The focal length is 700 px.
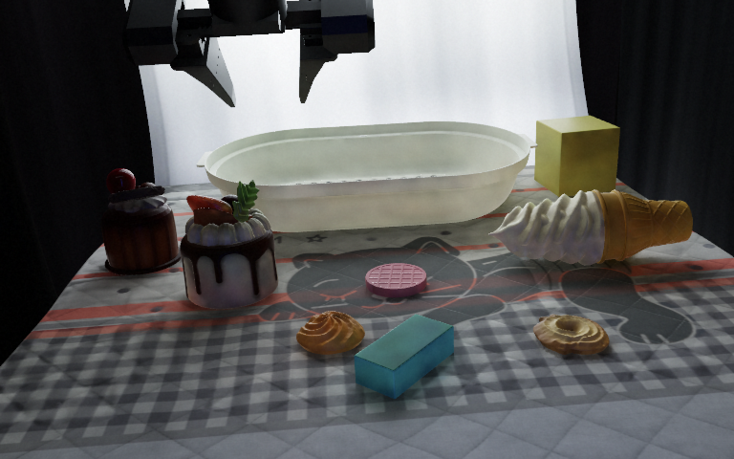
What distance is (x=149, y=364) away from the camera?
0.422m

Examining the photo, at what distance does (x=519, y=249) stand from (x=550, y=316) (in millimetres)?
90

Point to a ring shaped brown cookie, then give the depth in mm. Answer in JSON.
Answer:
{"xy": [569, 330], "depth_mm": 428}

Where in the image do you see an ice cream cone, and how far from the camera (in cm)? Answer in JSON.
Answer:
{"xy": [527, 230], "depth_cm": 50.6}

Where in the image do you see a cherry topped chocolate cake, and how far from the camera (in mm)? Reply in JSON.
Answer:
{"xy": [139, 227], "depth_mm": 539}

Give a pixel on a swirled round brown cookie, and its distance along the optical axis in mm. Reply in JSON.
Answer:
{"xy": [322, 336], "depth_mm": 423}

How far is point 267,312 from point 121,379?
10.7 centimetres

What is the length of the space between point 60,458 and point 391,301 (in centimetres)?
22.7

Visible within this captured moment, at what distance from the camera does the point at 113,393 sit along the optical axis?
0.395m

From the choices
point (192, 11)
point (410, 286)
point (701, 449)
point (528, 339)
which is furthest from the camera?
point (192, 11)

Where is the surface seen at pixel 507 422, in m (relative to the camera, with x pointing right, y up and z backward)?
(0.071, -0.097, -0.353)

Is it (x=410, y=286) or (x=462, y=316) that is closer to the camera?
(x=462, y=316)

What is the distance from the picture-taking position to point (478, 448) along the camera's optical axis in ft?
1.100

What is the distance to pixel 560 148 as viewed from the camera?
2.153 feet

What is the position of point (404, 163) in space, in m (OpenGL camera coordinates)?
(0.042, 0.072, -0.771)

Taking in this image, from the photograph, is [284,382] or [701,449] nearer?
[701,449]

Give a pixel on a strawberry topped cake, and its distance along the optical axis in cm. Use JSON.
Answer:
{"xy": [230, 247], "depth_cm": 47.3}

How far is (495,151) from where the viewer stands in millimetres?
723

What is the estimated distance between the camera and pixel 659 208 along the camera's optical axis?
0.506 m

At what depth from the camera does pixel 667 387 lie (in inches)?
14.69

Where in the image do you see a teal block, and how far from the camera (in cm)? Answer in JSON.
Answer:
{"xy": [396, 366], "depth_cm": 37.2}

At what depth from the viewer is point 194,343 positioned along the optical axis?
1.454 feet
